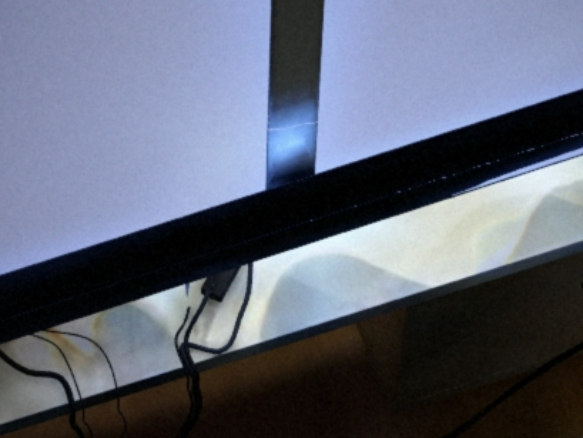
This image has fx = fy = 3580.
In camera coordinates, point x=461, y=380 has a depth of 5.17 metres.
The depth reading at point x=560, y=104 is 4.14 metres.
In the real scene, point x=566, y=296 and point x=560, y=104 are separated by 0.94 metres, point to point.
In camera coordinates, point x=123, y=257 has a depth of 4.07 metres.
